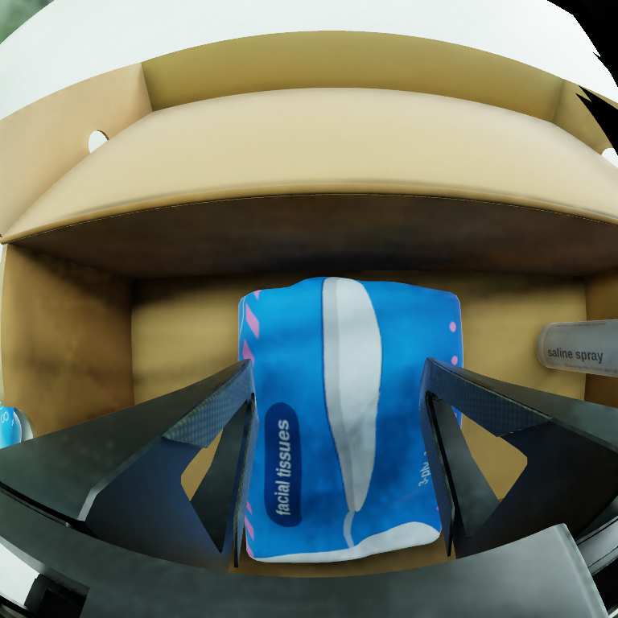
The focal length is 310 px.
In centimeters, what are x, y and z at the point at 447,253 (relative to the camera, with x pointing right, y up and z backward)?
(5.6, 2.3, -11.3)

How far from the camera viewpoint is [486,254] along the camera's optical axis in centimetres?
11.2

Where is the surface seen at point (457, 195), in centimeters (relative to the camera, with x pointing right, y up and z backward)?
(3.4, 2.6, -6.2)

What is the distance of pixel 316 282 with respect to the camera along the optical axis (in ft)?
0.381

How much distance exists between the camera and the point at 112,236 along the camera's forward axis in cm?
8.1

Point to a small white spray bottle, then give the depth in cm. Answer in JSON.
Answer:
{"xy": [581, 345], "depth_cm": 10.6}

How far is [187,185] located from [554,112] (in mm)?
259

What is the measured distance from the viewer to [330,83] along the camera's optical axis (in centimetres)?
15.6

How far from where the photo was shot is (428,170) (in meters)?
0.069

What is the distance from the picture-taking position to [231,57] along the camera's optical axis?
141 millimetres

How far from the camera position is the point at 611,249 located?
84 mm

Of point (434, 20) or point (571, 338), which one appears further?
point (434, 20)

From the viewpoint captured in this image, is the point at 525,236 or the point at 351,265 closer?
the point at 525,236

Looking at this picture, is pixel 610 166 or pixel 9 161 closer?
pixel 9 161

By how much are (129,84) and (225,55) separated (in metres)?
0.063

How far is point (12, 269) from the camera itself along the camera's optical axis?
0.237 ft

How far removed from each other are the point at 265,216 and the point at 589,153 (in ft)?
0.631

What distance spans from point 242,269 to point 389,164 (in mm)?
92
